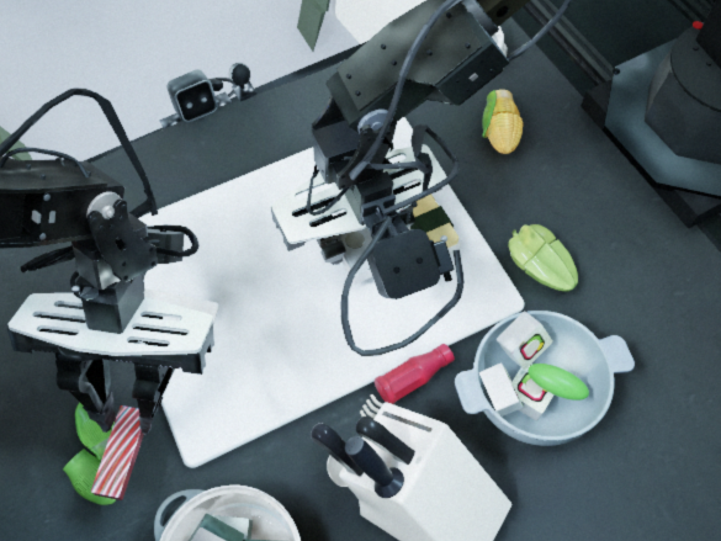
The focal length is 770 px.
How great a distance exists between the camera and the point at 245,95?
0.89 metres

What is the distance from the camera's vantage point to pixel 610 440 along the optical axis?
70.5 centimetres

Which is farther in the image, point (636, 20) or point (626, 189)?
point (636, 20)

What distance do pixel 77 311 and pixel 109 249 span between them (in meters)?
0.10

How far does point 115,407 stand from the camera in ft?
2.37

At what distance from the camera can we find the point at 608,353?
2.251 feet

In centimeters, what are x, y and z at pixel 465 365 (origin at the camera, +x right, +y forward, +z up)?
(10.0, 74.0, -9.1)

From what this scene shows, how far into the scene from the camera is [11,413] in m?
0.72

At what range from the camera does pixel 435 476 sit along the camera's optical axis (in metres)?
0.57

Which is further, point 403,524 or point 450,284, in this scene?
point 450,284

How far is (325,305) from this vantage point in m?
0.77

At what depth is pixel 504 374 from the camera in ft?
2.19

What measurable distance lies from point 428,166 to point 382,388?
22.0 centimetres

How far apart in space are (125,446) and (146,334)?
0.12 m

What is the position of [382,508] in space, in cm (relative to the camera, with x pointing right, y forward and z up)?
(1.7, 59.2, -18.3)

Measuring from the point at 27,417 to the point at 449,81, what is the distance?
0.50 metres
